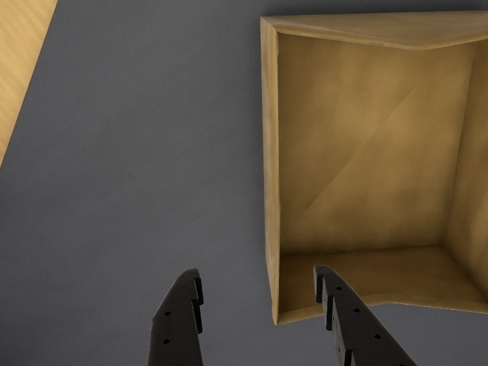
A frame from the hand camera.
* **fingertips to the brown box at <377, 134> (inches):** 4
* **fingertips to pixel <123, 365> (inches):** 6
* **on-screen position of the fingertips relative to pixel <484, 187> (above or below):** below
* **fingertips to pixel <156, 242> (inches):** 4
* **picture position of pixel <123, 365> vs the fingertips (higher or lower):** lower
